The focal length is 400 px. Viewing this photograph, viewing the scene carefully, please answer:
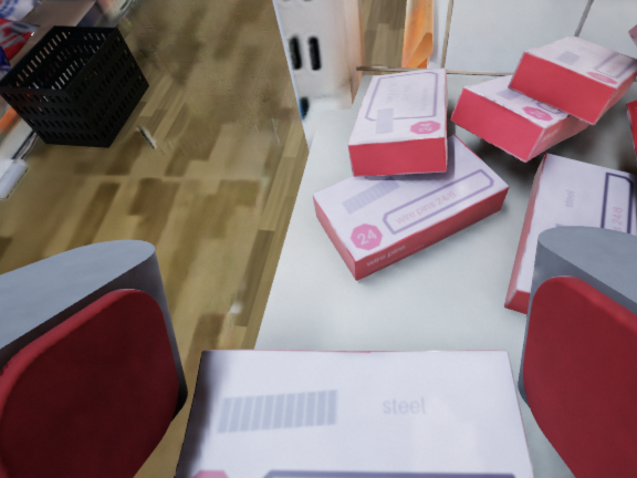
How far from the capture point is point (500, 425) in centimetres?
7.3

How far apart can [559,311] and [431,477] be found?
37 mm

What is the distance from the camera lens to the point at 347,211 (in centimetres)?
14.5

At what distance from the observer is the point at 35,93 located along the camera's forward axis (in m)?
1.506

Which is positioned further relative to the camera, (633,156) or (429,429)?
(633,156)

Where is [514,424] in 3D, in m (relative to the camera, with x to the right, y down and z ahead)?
(0.037, 0.035, 0.072)

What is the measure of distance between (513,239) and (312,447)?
11.2 centimetres

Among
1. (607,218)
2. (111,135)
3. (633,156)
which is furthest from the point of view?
(111,135)

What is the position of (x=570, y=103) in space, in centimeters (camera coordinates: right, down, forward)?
(9.3, -5.0, 13.9)

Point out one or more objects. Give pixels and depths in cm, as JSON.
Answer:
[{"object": "black crate", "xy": [102, 122], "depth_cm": 164.2}]

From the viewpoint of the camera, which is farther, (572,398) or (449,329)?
(449,329)

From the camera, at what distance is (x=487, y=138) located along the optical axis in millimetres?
147

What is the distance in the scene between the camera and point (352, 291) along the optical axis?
0.472 feet

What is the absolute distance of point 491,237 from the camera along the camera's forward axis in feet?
0.491

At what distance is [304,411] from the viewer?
8.0 centimetres

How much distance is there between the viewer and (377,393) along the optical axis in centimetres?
8.0

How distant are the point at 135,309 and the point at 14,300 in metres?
0.016

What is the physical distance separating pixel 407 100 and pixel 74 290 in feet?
0.453
